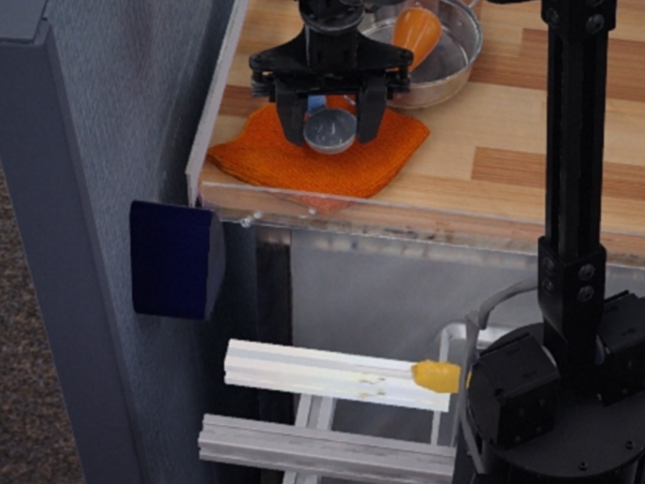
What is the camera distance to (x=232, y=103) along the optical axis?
4.202 feet

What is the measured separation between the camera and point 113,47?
3.664ft

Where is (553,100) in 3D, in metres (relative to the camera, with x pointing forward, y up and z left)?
(0.863, 0.064, -0.104)

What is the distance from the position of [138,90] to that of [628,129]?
327 millimetres

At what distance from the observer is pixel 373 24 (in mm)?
1325

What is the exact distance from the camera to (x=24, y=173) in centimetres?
104.1

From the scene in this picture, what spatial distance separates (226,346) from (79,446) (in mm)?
323

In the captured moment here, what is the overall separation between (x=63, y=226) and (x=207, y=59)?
13.79 inches

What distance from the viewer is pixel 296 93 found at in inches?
46.32

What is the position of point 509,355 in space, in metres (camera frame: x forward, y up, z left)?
(0.955, -0.057, -0.093)

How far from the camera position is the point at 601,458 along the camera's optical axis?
971 mm

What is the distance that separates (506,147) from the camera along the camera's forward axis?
125.6cm

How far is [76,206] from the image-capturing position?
1056 mm

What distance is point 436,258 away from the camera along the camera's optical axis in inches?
49.19

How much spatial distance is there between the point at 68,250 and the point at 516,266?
310 millimetres

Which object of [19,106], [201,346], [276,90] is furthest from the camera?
[201,346]

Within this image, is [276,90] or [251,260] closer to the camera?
[276,90]

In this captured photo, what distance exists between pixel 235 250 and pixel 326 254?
0.298 m

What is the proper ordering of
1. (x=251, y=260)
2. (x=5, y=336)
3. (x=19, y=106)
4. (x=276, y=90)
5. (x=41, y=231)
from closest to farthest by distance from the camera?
(x=19, y=106), (x=41, y=231), (x=276, y=90), (x=251, y=260), (x=5, y=336)

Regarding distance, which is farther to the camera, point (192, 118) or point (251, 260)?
point (251, 260)

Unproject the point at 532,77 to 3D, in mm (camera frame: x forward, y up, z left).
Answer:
(1299, 112, -143)

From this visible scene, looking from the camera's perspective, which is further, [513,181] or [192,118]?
[192,118]

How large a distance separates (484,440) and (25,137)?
0.950 feet
